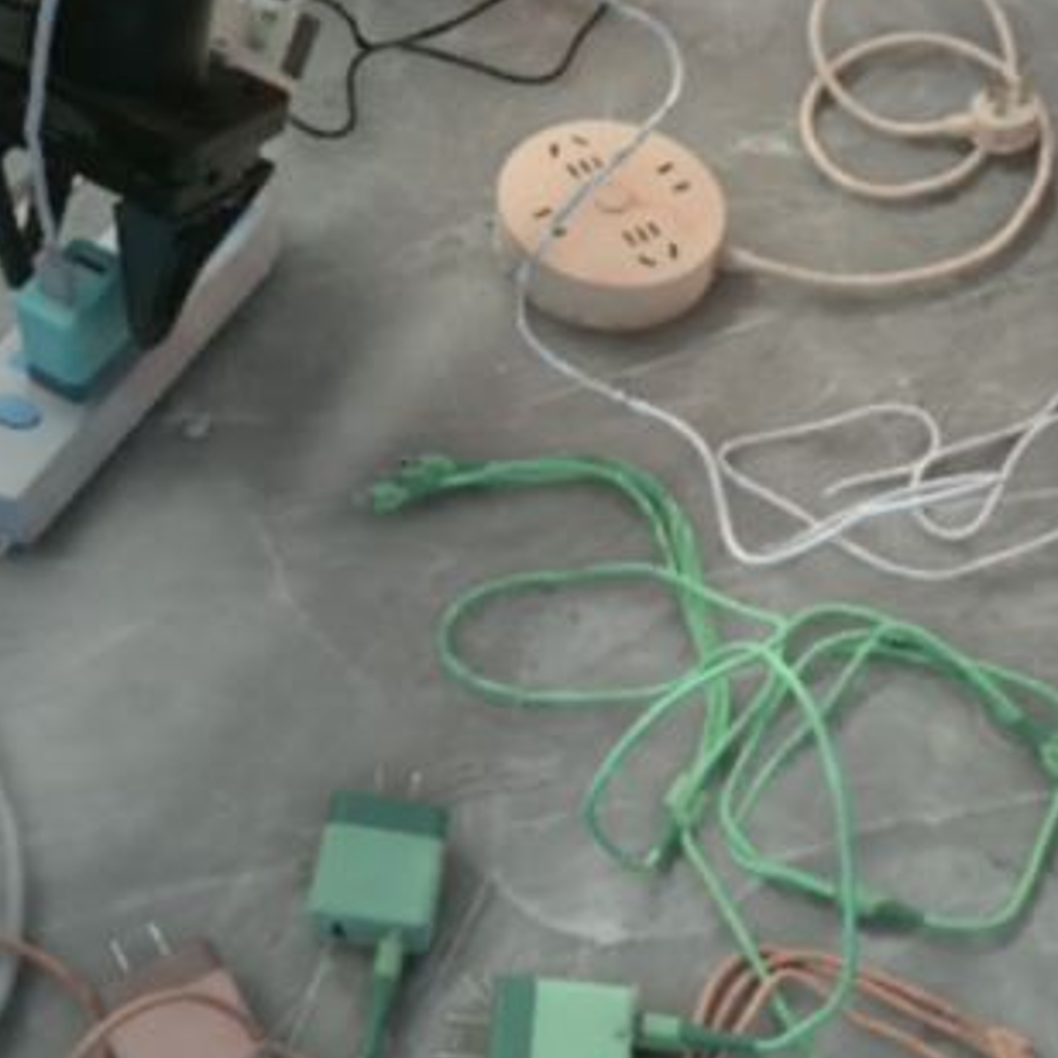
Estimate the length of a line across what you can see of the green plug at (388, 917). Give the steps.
Actual size ≈ 4.0 cm
Edge pixels: (309, 902), (432, 926)
Apparent size = √((432 − 309)² + (926 − 902)²) = 125 px
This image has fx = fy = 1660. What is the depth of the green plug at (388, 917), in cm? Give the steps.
Depth = focal length × actual size ÷ apparent size = 1660 × 4.0 ÷ 125 = 53.1 cm
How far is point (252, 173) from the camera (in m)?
0.584
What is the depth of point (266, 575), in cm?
63.2
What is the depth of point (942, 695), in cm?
64.8
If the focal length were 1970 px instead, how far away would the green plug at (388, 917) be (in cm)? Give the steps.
Depth = focal length × actual size ÷ apparent size = 1970 × 4.0 ÷ 125 = 63.0 cm
